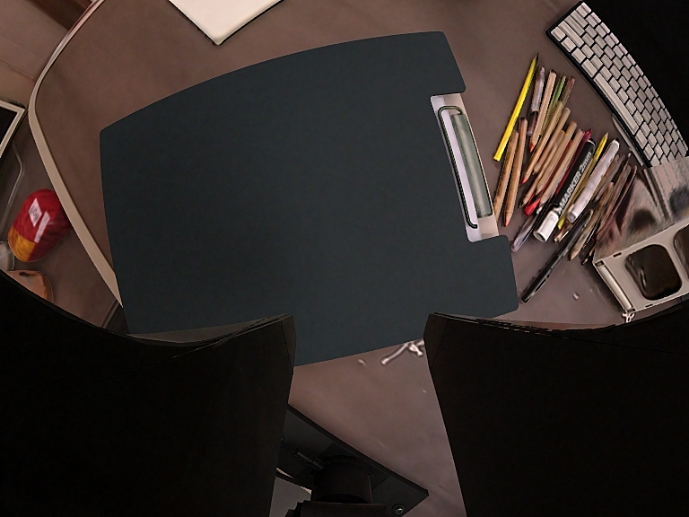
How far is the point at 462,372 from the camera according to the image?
0.069 metres

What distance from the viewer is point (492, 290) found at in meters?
0.221

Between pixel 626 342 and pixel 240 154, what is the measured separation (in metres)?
0.237

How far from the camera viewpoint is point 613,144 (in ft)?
0.914

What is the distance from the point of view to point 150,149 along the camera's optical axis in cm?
21.9

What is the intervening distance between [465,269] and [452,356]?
158mm

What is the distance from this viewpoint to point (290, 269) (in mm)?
222

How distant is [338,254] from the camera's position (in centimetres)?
22.1

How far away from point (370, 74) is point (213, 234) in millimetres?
169

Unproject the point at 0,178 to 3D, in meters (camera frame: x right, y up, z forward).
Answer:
(-0.808, 0.189, 0.417)

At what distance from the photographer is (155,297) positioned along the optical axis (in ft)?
0.736

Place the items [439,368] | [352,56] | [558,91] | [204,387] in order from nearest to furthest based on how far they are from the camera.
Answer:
[204,387] → [439,368] → [352,56] → [558,91]

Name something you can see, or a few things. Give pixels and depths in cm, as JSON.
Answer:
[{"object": "red yellow packet", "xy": [45, 225], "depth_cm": 35.8}, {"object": "long yellow pencil", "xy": [503, 144], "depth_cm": 28.8}, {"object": "dark grey clipboard", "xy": [320, 149], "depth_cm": 21.8}, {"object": "dark reddish-brown pen", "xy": [618, 200], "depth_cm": 28.5}]

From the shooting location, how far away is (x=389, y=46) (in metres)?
0.213

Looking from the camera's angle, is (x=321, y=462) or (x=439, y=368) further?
(x=321, y=462)

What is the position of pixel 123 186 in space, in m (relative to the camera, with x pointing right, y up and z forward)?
(-0.187, 0.061, 0.220)

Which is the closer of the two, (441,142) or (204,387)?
(204,387)

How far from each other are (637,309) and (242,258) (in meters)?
0.441
